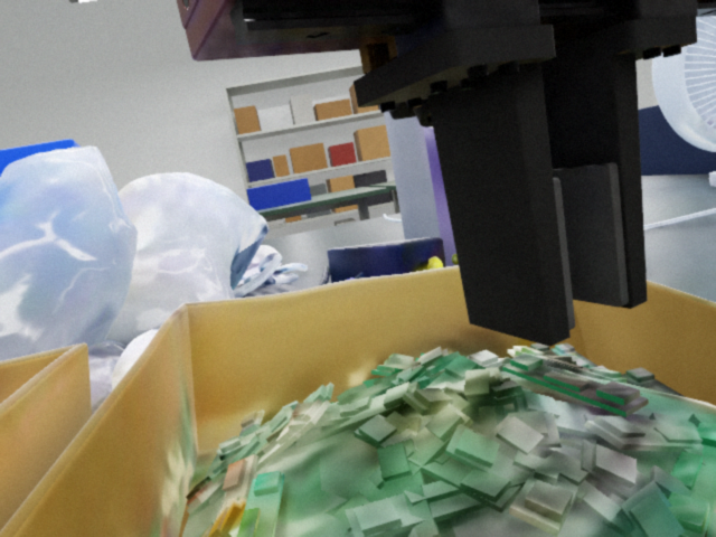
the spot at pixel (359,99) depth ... 116 mm.
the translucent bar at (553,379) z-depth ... 133 mm.
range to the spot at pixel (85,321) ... 338 mm.
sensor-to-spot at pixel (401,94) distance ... 110 mm.
